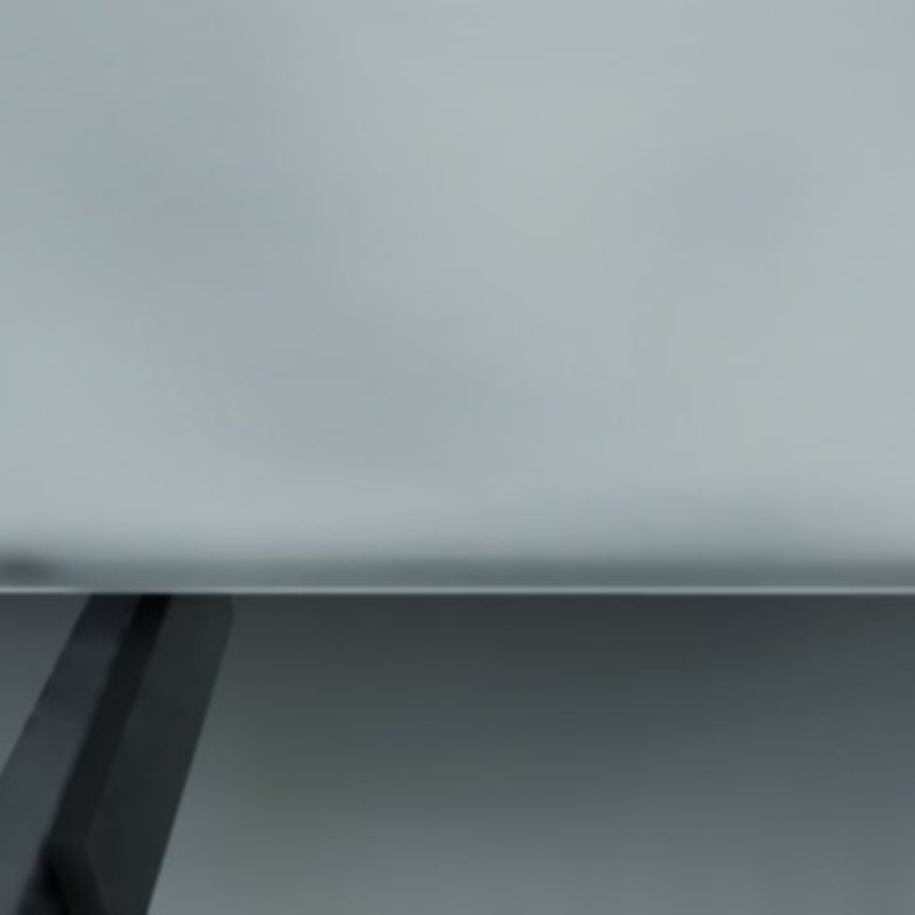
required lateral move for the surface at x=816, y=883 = right
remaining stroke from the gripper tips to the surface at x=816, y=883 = 7 centimeters
